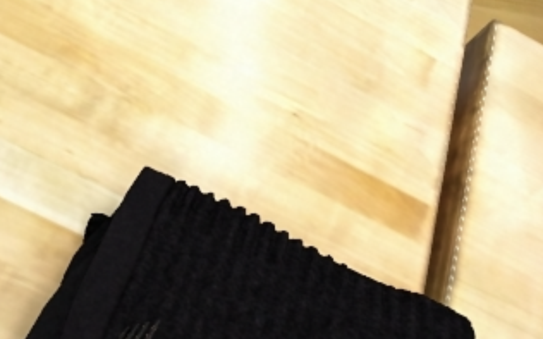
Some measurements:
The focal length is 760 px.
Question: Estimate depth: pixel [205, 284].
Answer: Close to 12.3 in.

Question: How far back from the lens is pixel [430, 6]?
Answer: It's about 20.0 in away.

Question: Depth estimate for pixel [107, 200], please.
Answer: 13.8 in from the camera.

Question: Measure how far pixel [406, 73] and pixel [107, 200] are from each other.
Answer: Just about 8.4 in.

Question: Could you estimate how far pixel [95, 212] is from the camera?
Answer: Approximately 13.5 in.

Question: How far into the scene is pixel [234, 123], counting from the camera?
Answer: Looks like 15.8 in.

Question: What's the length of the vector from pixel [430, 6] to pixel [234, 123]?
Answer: About 7.2 in apart.

